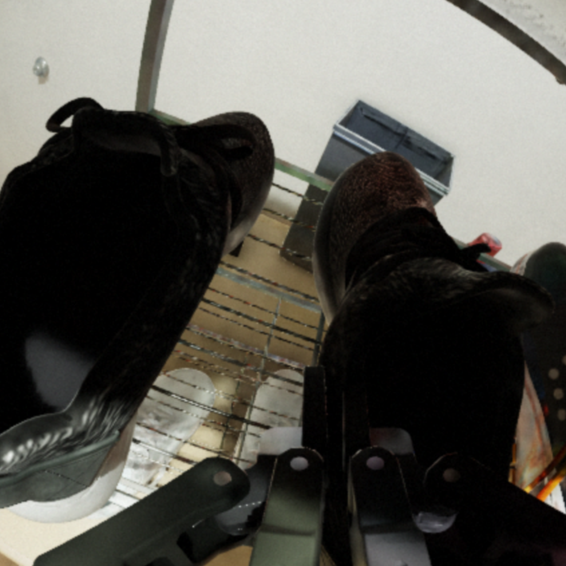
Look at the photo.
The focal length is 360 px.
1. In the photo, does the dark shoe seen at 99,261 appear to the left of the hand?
Yes.
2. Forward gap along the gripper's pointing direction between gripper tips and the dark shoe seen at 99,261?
Around 6.0 cm to go.
